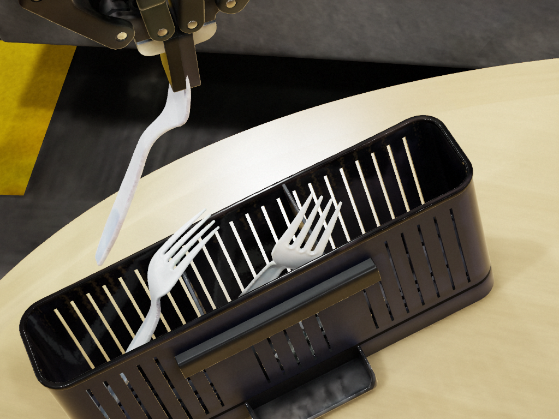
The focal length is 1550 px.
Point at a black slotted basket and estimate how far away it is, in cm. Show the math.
Position in the image: (415, 252)
Opposite edges: (66, 414), (479, 209)
Apparent size = √((479 − 66)² + (414 − 209)²) = 461 px
Real size ≈ 25.3 cm
Depth = focal length × real size / apparent size = 1550 × 25.3 / 461 = 85.1 cm
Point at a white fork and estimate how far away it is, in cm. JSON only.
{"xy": [177, 118], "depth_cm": 73.4}
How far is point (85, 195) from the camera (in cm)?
175.9
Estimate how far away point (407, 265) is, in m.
0.864
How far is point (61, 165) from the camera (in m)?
1.793
